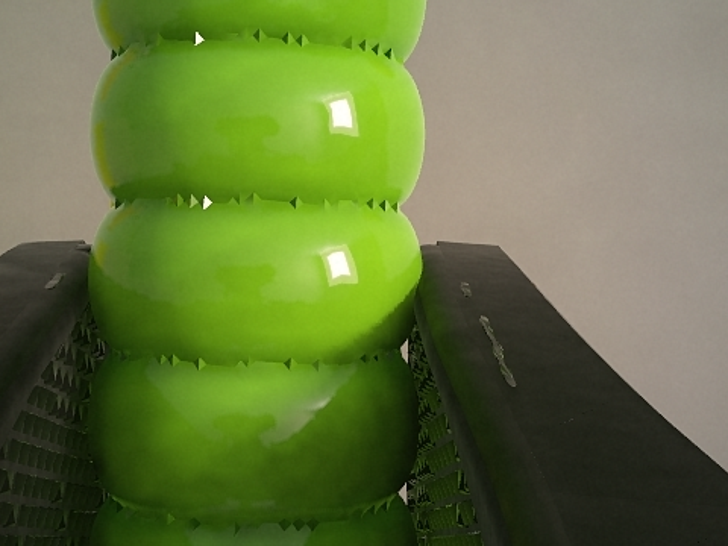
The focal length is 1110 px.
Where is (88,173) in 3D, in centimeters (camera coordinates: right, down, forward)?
(-4.6, -1.7, 18.5)

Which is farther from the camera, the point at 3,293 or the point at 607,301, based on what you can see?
the point at 607,301

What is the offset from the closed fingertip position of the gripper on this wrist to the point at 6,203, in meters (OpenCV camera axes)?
(-0.052, -0.018, 0.099)

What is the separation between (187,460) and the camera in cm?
6.6

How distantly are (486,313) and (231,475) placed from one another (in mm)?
18

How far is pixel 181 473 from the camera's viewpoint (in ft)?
0.216

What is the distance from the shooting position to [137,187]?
68mm

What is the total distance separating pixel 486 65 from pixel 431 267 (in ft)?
0.381

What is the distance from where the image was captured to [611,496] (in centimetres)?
4.8

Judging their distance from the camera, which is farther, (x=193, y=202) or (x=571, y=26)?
(x=571, y=26)

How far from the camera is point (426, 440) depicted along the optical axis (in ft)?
0.224

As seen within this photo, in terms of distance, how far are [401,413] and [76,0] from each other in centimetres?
13.4

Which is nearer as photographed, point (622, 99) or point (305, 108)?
point (305, 108)

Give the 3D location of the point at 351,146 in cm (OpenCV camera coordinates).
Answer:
(-0.1, -0.8, 6.7)

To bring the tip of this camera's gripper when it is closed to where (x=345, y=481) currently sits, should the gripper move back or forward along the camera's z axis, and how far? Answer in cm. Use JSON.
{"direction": "back", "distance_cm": 1.8}

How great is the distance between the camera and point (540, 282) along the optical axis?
0.613 ft

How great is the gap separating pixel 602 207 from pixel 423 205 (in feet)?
0.099

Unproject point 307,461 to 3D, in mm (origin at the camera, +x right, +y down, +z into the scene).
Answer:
(-3, 11, 66)

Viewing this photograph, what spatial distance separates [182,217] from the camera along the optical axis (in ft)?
0.218

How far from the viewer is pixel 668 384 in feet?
0.618

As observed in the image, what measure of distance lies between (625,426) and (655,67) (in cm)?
14.2

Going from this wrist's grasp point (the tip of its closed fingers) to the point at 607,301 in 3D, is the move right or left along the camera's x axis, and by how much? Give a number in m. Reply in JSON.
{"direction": "right", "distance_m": 0.049}

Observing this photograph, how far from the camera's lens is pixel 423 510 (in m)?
0.076

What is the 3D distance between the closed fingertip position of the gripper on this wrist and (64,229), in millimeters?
109
